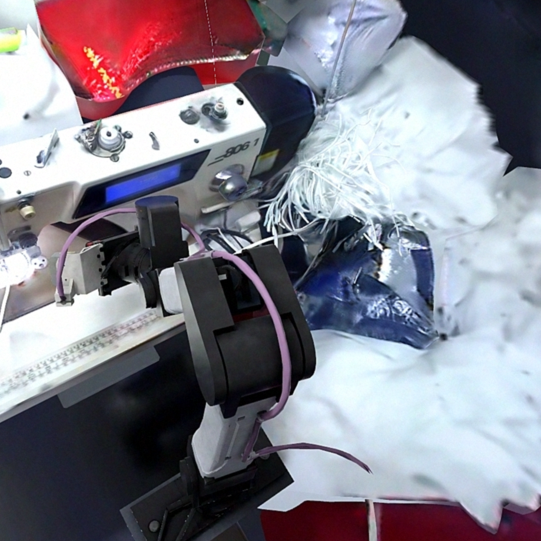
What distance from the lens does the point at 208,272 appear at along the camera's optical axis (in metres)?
0.464

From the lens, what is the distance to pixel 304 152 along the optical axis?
96.9 centimetres

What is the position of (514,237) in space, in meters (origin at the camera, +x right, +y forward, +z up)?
(0.507, 1.149, 0.068)

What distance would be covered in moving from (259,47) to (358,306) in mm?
508

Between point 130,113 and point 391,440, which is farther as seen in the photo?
point 391,440

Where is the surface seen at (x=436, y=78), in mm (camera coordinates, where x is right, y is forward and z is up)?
(346, 1155, 401)

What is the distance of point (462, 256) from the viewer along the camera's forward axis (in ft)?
3.727

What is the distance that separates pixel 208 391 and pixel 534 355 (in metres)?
0.796

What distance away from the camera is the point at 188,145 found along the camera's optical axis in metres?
0.778

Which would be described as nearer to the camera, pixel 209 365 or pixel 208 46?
pixel 209 365

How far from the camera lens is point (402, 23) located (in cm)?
110.4

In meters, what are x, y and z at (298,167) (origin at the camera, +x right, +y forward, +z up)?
(0.049, 0.967, 0.180)

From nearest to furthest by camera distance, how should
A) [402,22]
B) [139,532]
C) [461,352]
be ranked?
1. [139,532]
2. [461,352]
3. [402,22]

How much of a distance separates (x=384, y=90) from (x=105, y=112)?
0.545m

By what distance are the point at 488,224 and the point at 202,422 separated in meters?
0.837

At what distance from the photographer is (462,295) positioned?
1.095 metres

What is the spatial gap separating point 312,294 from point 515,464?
1.579 feet

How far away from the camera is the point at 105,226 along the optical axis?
917mm

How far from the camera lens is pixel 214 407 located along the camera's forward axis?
20.67 inches

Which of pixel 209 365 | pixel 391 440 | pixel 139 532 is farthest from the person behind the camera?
pixel 391 440

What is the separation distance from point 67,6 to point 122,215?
323mm

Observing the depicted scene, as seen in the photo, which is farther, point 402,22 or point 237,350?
point 402,22

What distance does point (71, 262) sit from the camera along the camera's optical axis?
0.725 meters
